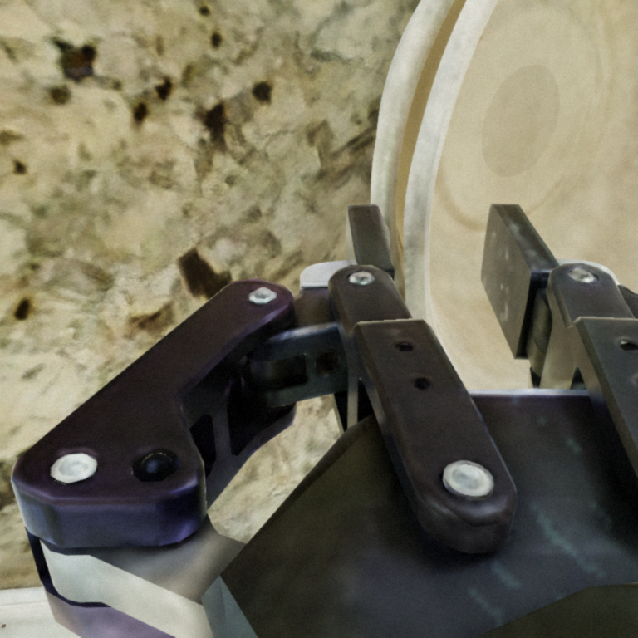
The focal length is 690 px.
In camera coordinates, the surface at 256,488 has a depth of 314 mm.
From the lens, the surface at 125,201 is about 218 mm away.
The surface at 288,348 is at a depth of 122 mm.
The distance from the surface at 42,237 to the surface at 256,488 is 157 mm.
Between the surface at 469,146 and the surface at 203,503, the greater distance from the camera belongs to the surface at 469,146.
